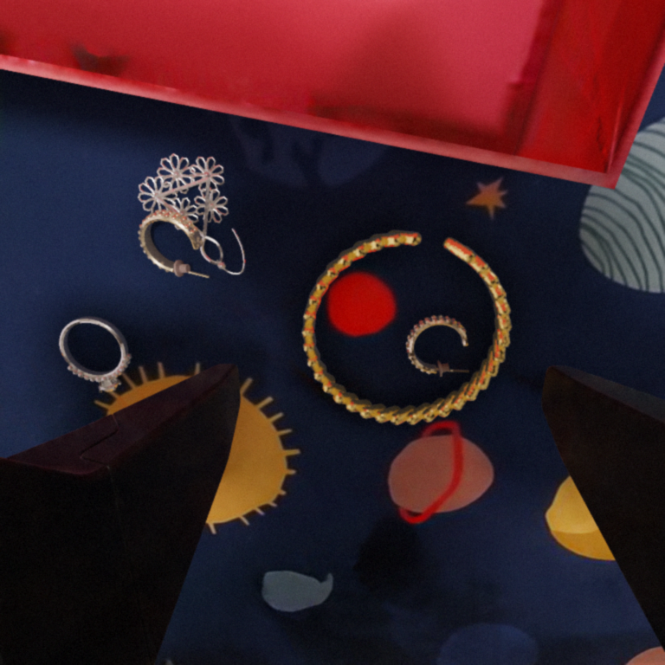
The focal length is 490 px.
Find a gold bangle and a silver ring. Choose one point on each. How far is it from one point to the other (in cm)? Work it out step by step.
Gold bangle: at (483, 377), depth ≈ 14.1 cm
Silver ring: at (110, 384), depth ≈ 14.9 cm
Offset across the image ≈ 11.2 cm
Depth offset = 14.9 - 14.1 = 0.8 cm
Total distance = √(offset across the image² + depth offset²) = √(11.2² + 0.8²) = 11.2 cm
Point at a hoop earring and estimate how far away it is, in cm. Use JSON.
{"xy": [188, 229], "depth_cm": 12.5}
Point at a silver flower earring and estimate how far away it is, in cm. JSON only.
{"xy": [158, 196], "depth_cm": 12.7}
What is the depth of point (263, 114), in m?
0.07
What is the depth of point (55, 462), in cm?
6.1
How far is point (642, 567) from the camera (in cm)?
7.9
